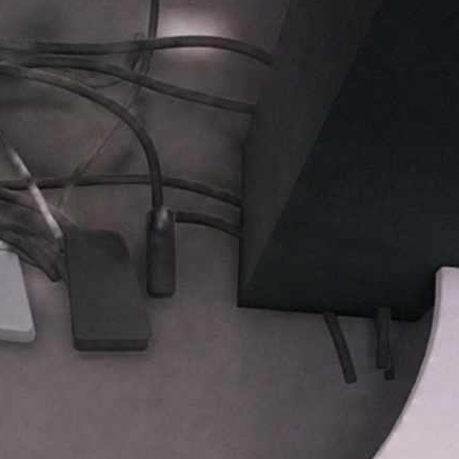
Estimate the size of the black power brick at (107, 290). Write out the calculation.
True size ≈ 9.1 cm
Edge pixels: (102, 229), (113, 351)
Size in pixels = √((113 - 102)² + (351 - 229)²) = 122 px
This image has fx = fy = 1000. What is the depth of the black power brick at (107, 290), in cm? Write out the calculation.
Depth = focal length · true size / size in pixels = 1000 · 9.1 / 122 = 74.6 cm
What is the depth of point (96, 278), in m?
0.73
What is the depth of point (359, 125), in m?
0.50
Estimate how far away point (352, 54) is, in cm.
45.1
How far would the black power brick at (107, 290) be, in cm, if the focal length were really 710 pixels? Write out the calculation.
Depth = focal length · true size / size in pixels = 710 · 9.1 / 122 = 53.0 cm
